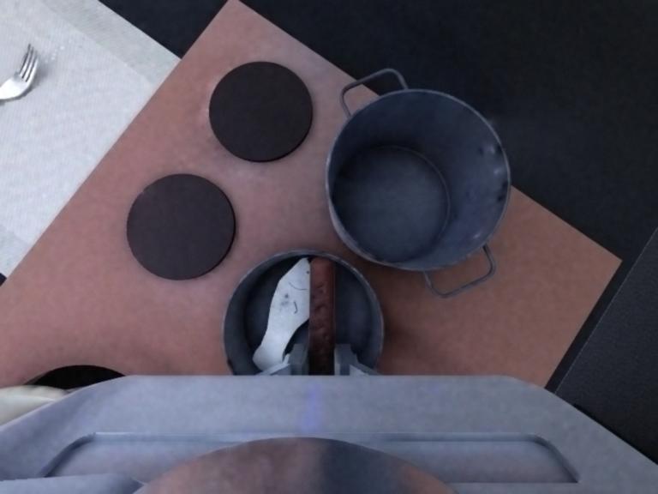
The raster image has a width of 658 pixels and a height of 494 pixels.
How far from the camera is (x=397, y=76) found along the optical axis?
15.1cm

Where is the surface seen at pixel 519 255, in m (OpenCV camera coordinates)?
(0.180, 0.008, 0.210)

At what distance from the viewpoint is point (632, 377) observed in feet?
3.416

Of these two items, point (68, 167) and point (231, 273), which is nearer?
point (231, 273)

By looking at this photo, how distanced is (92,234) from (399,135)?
0.296 m

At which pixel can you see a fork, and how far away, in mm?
(15, 82), 257 mm

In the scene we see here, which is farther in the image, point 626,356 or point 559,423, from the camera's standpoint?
point 626,356

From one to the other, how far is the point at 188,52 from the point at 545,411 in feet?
1.185

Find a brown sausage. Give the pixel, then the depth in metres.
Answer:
(317, 333), 0.157 metres

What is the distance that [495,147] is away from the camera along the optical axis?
147 millimetres

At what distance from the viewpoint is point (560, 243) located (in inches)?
8.31

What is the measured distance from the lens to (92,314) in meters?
0.205

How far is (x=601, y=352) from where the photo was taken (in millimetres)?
1048

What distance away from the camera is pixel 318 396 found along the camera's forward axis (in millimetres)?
89

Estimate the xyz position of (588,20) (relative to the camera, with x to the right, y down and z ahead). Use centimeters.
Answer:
(31.4, -27.5, 27.1)

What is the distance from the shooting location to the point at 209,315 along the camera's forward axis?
0.673 ft

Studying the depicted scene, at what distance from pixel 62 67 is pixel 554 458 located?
0.506m

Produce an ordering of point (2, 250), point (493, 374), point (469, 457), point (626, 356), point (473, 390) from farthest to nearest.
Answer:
point (626, 356) → point (2, 250) → point (493, 374) → point (473, 390) → point (469, 457)

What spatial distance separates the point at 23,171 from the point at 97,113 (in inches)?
4.10

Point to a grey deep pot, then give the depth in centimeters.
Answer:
(445, 161), 19.3 centimeters
